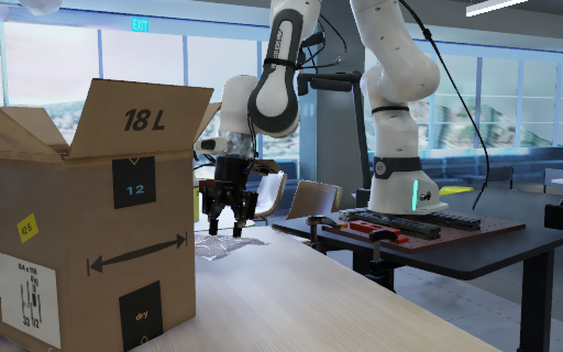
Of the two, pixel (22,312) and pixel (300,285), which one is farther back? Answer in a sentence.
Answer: Pixel (300,285) is further away.
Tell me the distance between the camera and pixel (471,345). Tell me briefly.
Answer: Roughly 63.7 cm.
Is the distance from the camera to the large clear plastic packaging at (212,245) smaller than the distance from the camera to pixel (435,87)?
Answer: yes
